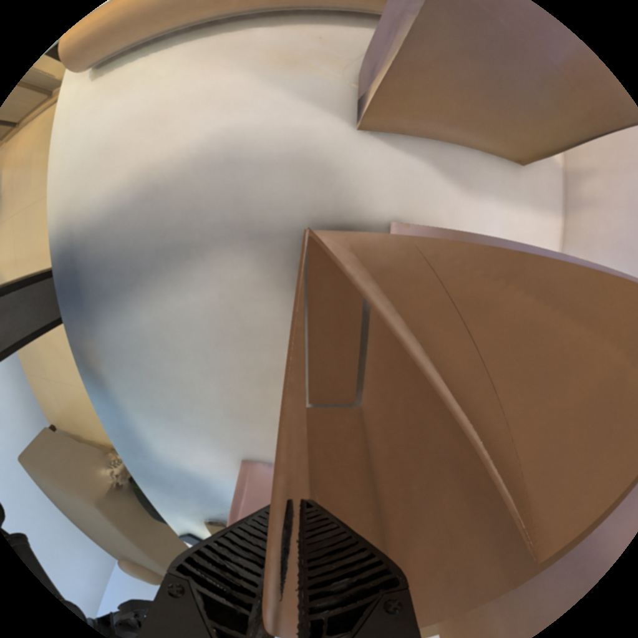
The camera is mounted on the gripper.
Depth reading at the spot at pixel <389, 550> (millimeters)? Return JSON.
=> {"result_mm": 136}
What depth would a depth sensor at the camera report for the spot at pixel <497, 249> (millimeters)? Return JSON.
=> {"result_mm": 63}
The spot at pixel <512, 110> or the spot at pixel <431, 279>: which one is farther away from the camera? Return JSON.
=> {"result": "spot at pixel <512, 110>"}
Is the spot at pixel <49, 275> farther from the camera than the spot at pixel <343, 488>? Return JSON.
=> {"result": true}
How far back from the lens is the spot at pixel <408, 38> (millimeters)? Return JSON.
=> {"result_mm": 83}
